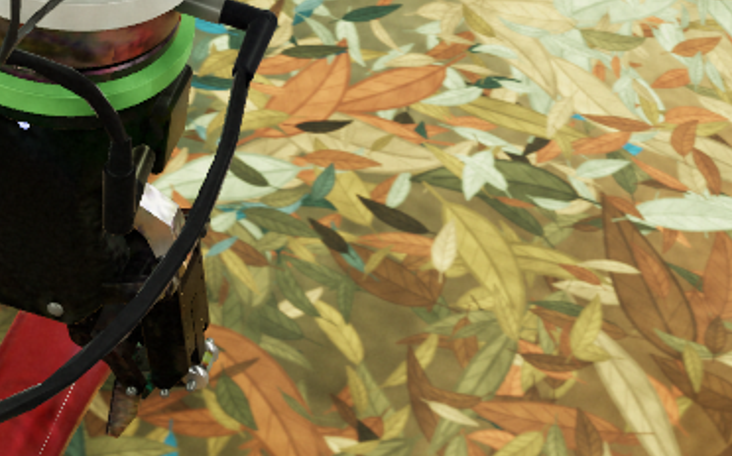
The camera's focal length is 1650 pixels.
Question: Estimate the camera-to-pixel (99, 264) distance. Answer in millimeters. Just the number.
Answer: 575

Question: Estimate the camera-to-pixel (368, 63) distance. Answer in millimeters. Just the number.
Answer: 923

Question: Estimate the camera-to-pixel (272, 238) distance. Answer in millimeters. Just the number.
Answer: 816

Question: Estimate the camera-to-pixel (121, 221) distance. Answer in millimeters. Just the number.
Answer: 522

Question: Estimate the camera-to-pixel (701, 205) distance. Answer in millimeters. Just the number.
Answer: 894

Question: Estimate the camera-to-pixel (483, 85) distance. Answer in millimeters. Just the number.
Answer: 929

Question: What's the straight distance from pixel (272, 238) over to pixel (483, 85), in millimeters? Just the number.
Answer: 181

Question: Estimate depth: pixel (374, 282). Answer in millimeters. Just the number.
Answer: 809

